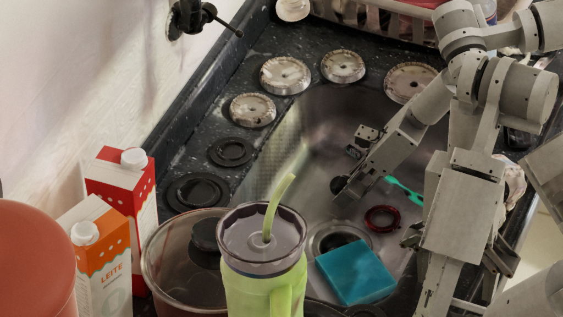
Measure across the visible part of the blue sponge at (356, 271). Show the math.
Actual span ≈ 8.6 cm
Edge pixels: (331, 289), (378, 258)
Apparent span = √((378 − 331)² + (289 − 258)²) = 56 px
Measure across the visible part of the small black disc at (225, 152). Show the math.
Actual span ≈ 6.8 cm
Edge pixels: (208, 152), (253, 152)
Apparent span = 253 − 208 = 45 px
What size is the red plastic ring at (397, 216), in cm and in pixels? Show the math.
Actual span ≈ 5.6 cm
Edge pixels: (364, 219), (400, 219)
Apparent span = 400 − 364 = 36 px
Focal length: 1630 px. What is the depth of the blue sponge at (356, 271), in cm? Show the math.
Distance from the camera = focal length × actual span / apparent span = 1630 × 8.6 / 56 = 250.3 cm
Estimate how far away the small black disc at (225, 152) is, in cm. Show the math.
Distance from the camera = focal length × actual span / apparent span = 1630 × 6.8 / 45 = 246.3 cm
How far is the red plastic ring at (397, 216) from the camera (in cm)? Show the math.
Distance from the camera = focal length × actual span / apparent span = 1630 × 5.6 / 36 = 253.6 cm
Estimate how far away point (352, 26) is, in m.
2.656
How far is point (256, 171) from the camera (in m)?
2.460
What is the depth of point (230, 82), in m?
2.574
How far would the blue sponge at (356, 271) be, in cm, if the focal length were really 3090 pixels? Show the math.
Distance from the camera = focal length × actual span / apparent span = 3090 × 8.6 / 56 = 474.5 cm
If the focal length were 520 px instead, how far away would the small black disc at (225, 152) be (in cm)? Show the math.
Distance from the camera = focal length × actual span / apparent span = 520 × 6.8 / 45 = 78.6 cm
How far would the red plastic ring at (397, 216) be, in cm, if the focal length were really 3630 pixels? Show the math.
Distance from the camera = focal length × actual span / apparent span = 3630 × 5.6 / 36 = 564.7 cm
